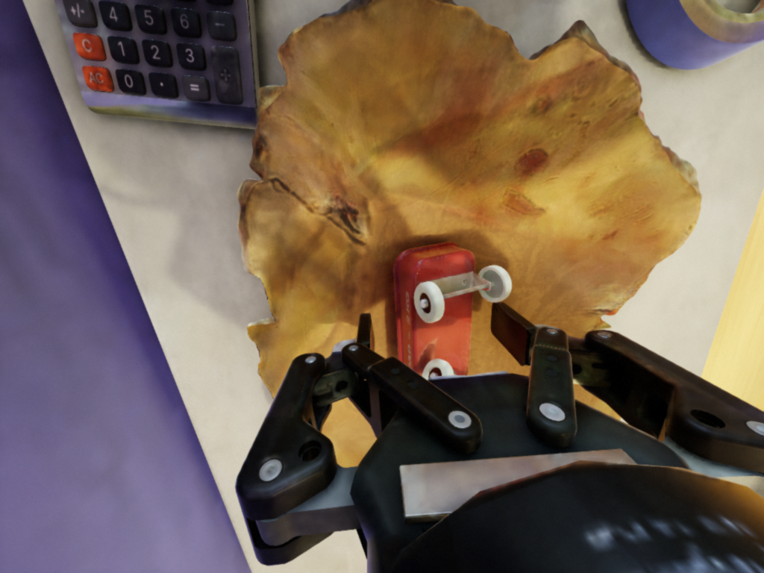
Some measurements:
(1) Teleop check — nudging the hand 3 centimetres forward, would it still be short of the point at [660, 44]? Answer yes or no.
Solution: No.
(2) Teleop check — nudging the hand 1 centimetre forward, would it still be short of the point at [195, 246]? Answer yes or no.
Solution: Yes.
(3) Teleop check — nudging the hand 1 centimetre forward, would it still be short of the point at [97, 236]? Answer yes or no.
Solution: Yes.
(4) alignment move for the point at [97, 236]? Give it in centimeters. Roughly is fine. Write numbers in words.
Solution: Twenty-two centimetres to the left, five centimetres up.
